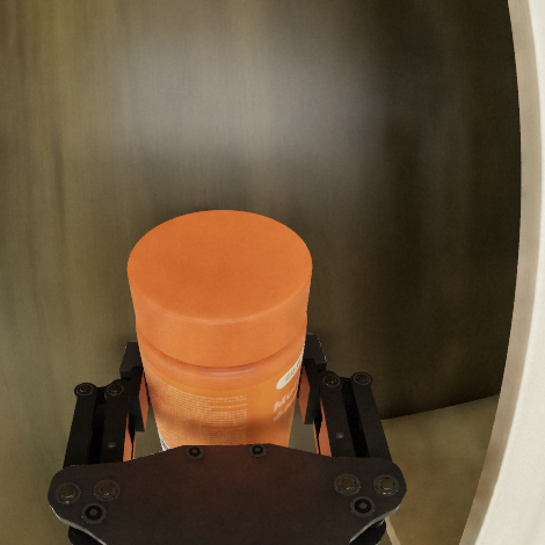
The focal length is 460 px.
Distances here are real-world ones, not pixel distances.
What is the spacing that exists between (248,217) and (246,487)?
0.264 ft

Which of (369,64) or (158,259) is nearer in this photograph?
(158,259)

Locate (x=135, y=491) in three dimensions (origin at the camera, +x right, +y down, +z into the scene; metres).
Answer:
(-0.032, 0.056, 0.102)

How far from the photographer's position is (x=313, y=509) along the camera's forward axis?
0.334 feet

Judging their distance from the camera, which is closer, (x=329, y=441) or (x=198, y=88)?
(x=329, y=441)

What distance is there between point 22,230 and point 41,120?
0.163 feet

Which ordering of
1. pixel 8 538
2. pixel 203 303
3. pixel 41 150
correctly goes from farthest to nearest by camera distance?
pixel 8 538 > pixel 41 150 > pixel 203 303

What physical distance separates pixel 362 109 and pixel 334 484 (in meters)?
0.15

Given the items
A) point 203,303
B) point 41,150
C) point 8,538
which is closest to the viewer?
point 203,303

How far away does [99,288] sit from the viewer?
0.19 meters

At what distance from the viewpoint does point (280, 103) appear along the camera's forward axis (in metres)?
0.18

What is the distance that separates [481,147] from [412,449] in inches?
5.65

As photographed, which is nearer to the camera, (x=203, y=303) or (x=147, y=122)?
(x=203, y=303)

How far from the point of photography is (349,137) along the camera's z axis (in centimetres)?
18.7

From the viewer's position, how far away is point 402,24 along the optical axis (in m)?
0.18

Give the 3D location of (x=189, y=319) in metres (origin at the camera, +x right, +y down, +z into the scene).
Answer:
(-0.019, 0.011, 0.107)

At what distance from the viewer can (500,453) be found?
0.09m

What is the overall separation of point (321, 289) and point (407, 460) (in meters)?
0.09

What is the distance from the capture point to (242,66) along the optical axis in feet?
0.57

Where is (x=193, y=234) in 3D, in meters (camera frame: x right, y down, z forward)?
(-0.024, -0.011, 0.134)

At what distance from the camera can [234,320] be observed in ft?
0.35

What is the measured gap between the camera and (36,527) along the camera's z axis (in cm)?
22.7

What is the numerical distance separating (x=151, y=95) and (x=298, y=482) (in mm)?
152
